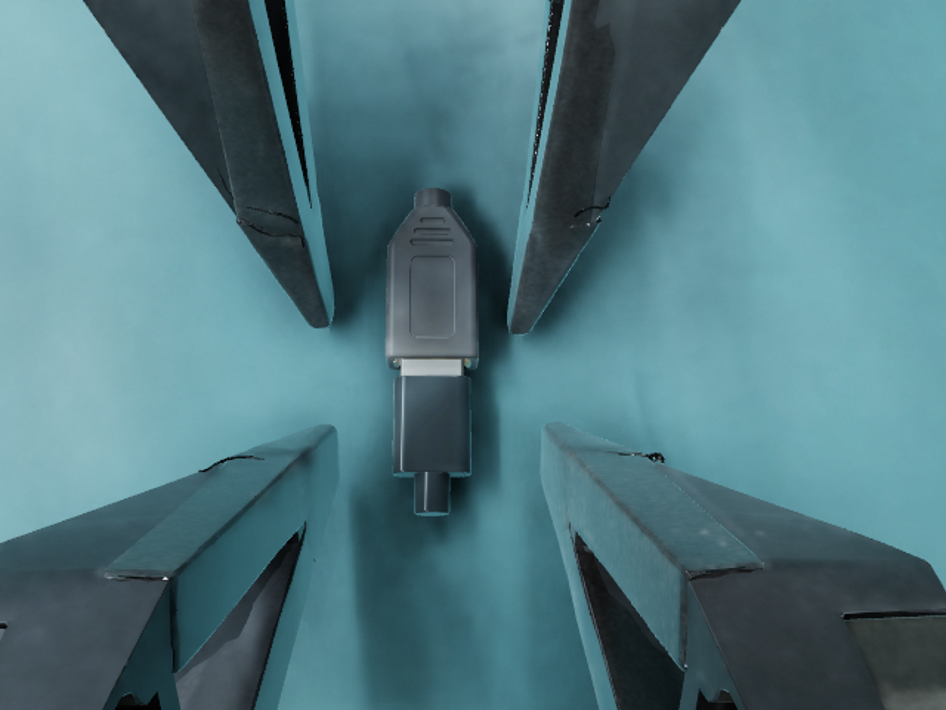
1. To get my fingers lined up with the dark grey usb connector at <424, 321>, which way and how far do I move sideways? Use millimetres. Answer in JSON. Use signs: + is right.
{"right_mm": -3}
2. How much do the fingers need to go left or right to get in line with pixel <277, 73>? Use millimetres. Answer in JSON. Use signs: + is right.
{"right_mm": -24}
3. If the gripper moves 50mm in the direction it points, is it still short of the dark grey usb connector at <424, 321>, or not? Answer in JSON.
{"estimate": false}
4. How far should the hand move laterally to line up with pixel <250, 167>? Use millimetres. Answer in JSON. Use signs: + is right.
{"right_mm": -29}
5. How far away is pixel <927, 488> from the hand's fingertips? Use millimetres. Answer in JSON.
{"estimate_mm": 94}
